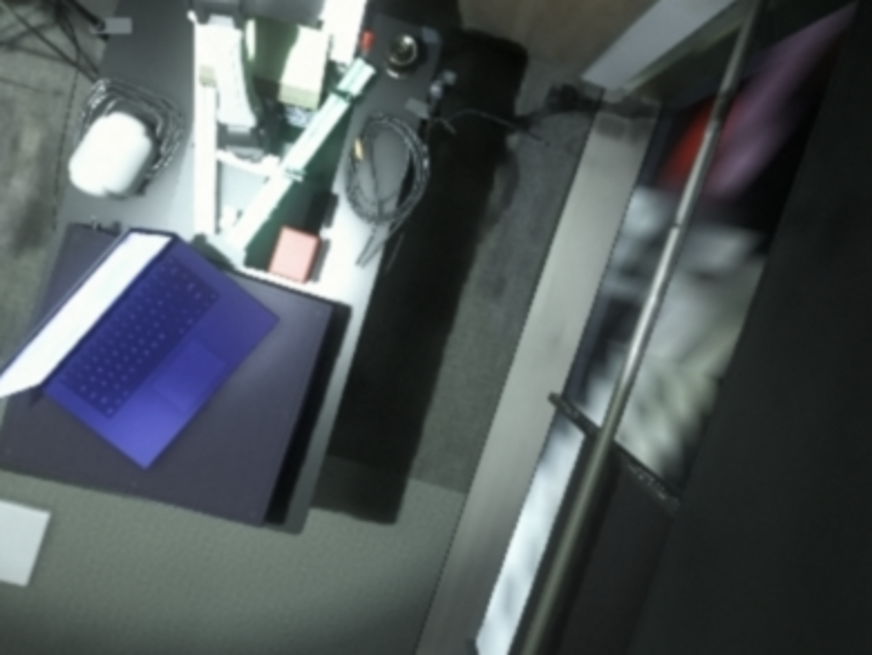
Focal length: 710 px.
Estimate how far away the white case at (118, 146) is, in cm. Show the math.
Actual size ≈ 15.4 cm
Edges: (93, 194), (134, 118)
Size in pixels = sqrt((134 - 93)^2 + (194 - 118)^2) = 86 px
Depth = focal length * actual size / size in pixels = 710 * 15.4 / 86 = 127.1 cm
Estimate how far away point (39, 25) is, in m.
2.156
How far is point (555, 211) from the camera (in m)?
2.462
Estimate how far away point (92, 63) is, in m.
2.198
